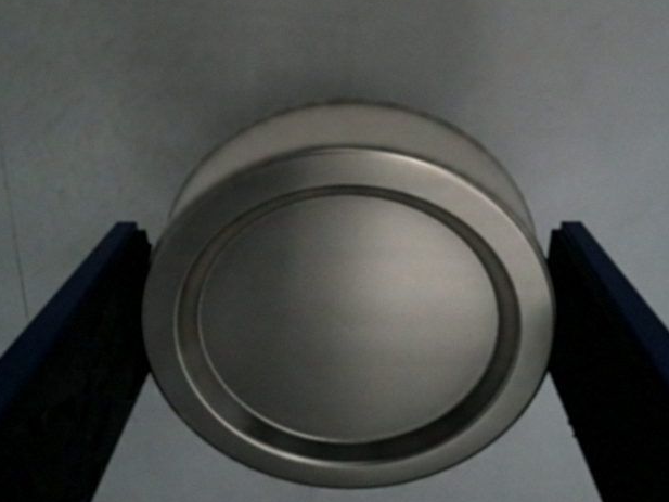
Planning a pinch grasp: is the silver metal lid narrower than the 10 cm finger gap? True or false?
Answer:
True.
